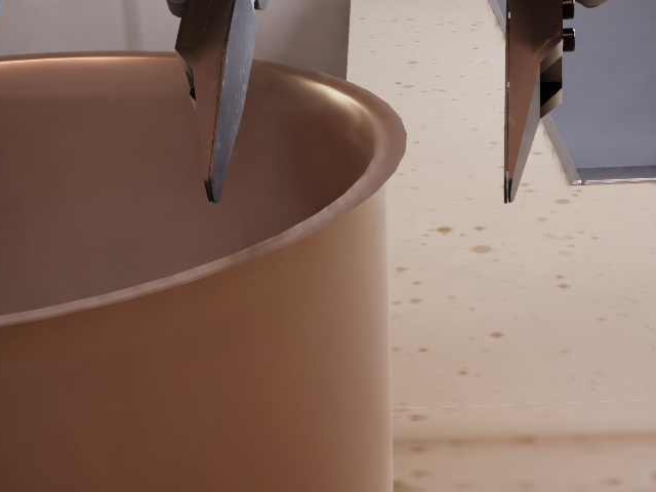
<question>How far into the scene is point (418, 457), counting from the camera?</question>
<answer>16.7 inches</answer>
<question>How far away does point (138, 117) sit from the point where this was shot?</question>
<answer>15.6 inches</answer>
<question>Estimate the real-world distance between point (138, 117) and point (550, 441).</question>
<answer>6.6 inches</answer>
<question>Estimate the camera's range to point (38, 243).</question>
<answer>16.3 inches</answer>
<question>Point (451, 136) and point (648, 193): distance?</question>
<answer>5.5 inches</answer>
